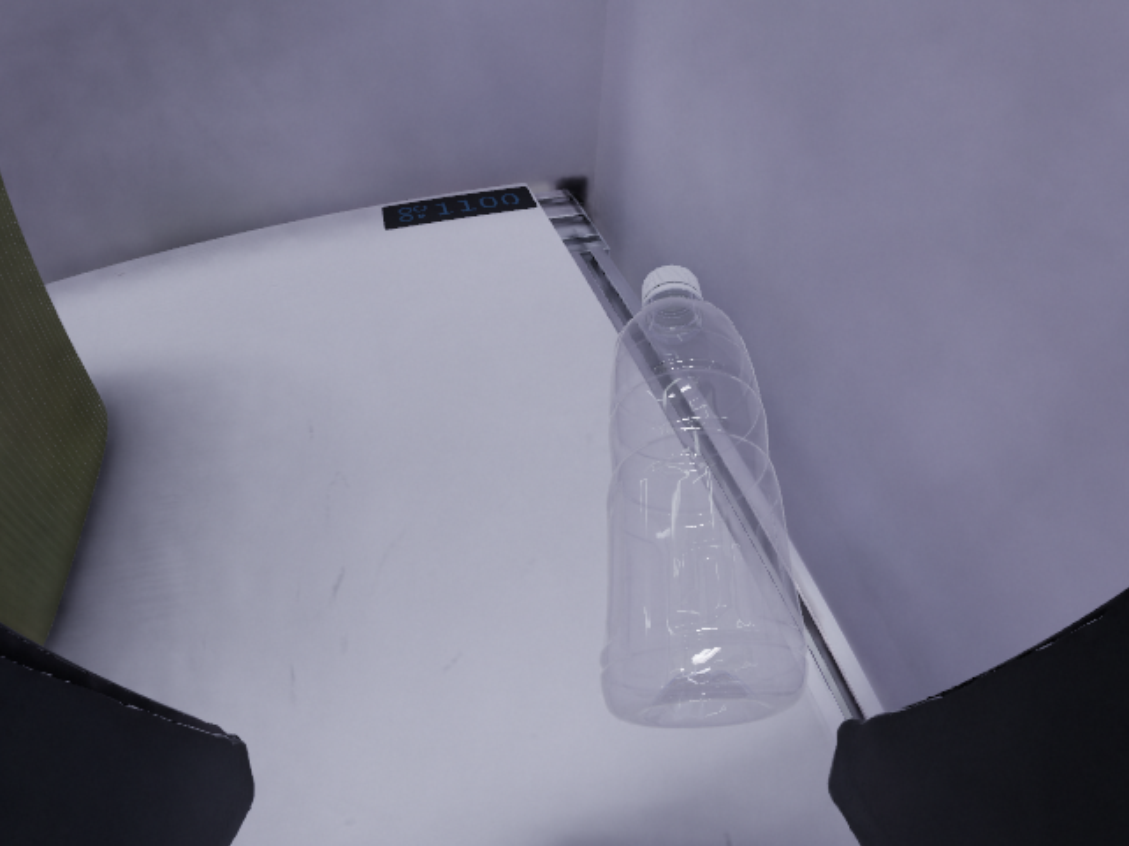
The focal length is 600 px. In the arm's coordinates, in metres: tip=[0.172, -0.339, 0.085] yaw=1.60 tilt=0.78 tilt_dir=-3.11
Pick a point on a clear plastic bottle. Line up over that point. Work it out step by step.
Clear plastic bottle: pixel (706, 419)
Going straight down, the gripper lands at: (532, 801)
Offset right in the image ≈ 0.061 m
Offset up in the image ≈ 0.117 m
Image right, in the arm's axes = (cos(yaw), sin(yaw)) = (cos(1.60), sin(1.60)) = (-0.029, 1.000)
Image up, in the arm's axes = (-sin(yaw), cos(yaw)) = (-1.000, -0.029)
Move = offset right × image right + offset up × image up = 0.061 × (-0.029, 1.000) + 0.117 × (-1.000, -0.029) = (-0.119, 0.058) m
Goal = tip + move = (0.172, -0.339) + (-0.119, 0.058) = (0.053, -0.281) m
Length of the move = √((-0.119)² + 0.058²) = 0.132 m
Lined up already (within 0.02 m)? 0.132 ≥ 0.02, so no
